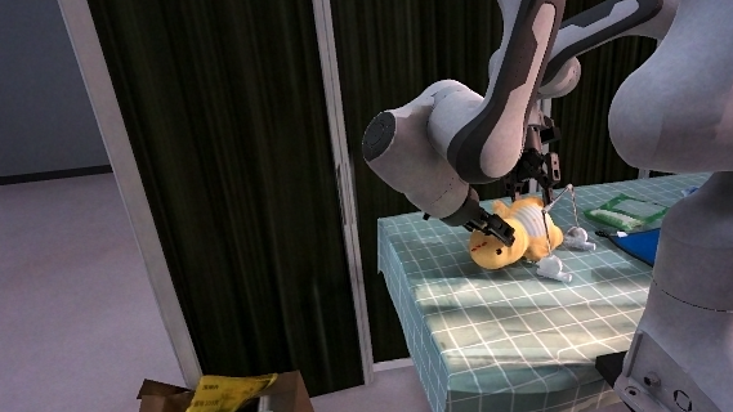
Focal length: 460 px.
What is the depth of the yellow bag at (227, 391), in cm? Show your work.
True span ≈ 10.9 cm
Edge pixels: (220, 376), (236, 410)
Span in the image = √((236 − 220)² + (410 − 376)²) = 38 px
Distance = focal length × true span / span in the image = 460 × 10.9 / 38 = 131.9 cm
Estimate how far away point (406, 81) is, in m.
1.271
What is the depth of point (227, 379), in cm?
133.6
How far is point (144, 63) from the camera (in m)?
1.073
